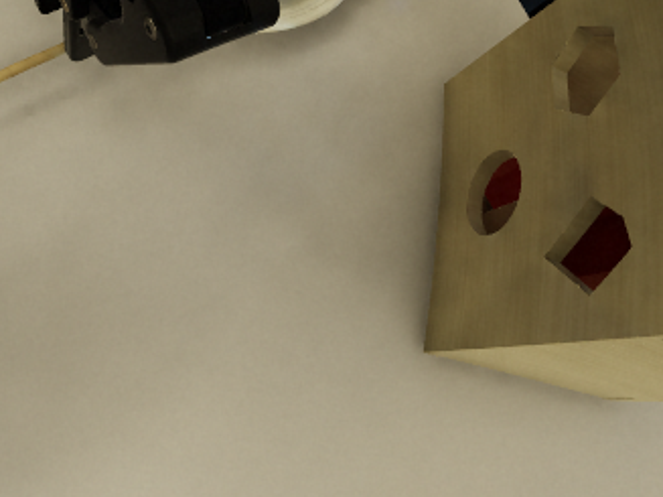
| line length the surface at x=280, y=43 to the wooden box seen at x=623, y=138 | 0.150 m |
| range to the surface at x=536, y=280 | 0.199 m |
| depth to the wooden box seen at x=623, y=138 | 0.174 m |
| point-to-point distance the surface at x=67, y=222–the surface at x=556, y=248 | 0.174 m |
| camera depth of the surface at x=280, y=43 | 0.257 m |
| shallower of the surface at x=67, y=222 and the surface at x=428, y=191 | the surface at x=67, y=222 |
